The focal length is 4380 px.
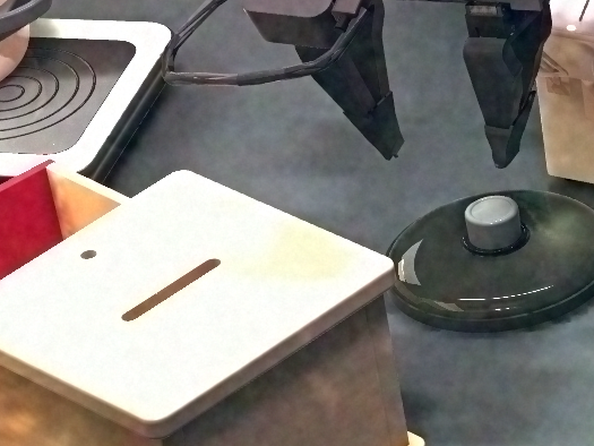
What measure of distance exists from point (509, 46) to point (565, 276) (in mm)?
130

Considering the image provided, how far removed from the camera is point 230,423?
6.253 feet

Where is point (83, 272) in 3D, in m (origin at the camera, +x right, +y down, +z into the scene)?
(-0.096, 0.022, 1.974)

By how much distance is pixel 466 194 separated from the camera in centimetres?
218.7

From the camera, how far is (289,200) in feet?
7.243

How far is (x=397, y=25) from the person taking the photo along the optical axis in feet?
7.678

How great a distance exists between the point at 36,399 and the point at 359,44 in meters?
0.263

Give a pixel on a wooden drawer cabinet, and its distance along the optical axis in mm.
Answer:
[208, 412], 1894 mm

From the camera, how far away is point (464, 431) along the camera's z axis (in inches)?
79.30

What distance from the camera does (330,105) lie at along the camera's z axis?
2.280 meters

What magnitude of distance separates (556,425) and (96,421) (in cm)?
22.7

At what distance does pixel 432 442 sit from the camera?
6.599 feet

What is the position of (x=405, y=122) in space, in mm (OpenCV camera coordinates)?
(56, -52, 2254)

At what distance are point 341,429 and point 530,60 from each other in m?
0.210

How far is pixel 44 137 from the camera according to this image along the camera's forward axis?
2.230 m
